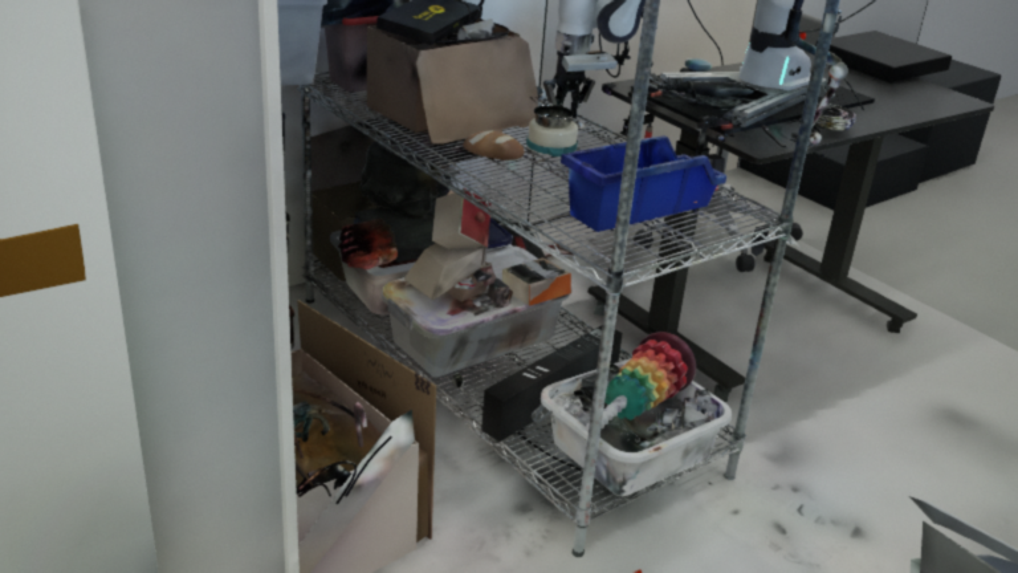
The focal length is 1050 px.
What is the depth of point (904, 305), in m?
3.489
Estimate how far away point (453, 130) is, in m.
2.559
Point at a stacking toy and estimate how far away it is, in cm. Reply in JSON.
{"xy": [626, 386], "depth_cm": 232.8}
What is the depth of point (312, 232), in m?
3.133
